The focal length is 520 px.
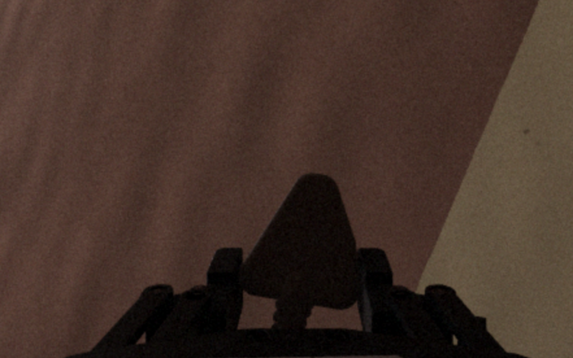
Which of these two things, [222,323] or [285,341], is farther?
[222,323]

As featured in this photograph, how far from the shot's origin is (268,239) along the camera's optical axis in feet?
0.514

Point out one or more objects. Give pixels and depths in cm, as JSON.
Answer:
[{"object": "plug", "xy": [305, 266], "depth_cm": 15.4}]

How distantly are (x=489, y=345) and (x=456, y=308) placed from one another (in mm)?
16

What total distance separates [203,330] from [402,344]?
0.168ft

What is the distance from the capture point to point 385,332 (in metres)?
0.133

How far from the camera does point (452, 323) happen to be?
120 mm

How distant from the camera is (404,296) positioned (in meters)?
0.135

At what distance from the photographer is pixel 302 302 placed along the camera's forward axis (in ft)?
0.497

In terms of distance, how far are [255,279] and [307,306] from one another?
1.6 centimetres

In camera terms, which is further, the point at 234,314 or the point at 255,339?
the point at 234,314

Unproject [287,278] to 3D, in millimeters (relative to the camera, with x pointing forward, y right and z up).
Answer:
(154, 1, -27)

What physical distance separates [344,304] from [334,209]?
0.085ft

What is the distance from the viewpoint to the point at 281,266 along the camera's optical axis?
0.155 meters

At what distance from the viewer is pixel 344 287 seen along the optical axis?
15.2cm

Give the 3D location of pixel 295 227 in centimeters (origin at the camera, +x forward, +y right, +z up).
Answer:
(15.7, 0.3, -1.3)

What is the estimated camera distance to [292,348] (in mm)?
105

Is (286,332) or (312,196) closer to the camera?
(286,332)
